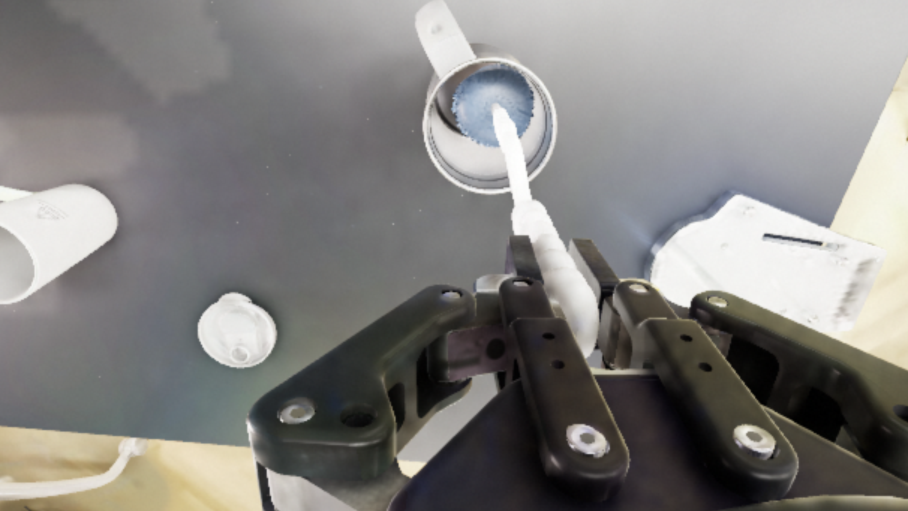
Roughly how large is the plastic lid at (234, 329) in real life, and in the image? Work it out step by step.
True size: about 8.9 cm
Edges: (210, 305), (264, 359)
Apparent size = sqrt((264 - 210)^2 + (359 - 305)^2) = 76 px
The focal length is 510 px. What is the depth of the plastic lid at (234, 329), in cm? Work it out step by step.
Distance from the camera = focal length * true size / apparent size = 510 * 8.9 / 76 = 59.7 cm
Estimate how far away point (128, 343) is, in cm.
61.8
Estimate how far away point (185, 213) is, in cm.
55.9
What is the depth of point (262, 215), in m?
0.564
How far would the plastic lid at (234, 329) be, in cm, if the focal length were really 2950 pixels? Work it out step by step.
Distance from the camera = focal length * true size / apparent size = 2950 * 8.9 / 76 = 345.5 cm
